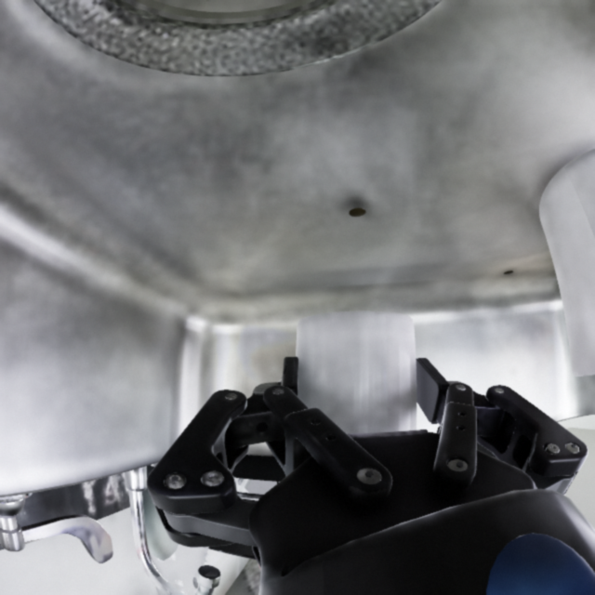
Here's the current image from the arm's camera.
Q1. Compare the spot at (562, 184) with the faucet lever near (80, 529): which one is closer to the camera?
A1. The spot at (562, 184).

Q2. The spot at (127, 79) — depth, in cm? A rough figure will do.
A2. Approximately 6 cm.

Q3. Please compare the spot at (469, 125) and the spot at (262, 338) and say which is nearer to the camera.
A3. The spot at (469, 125).

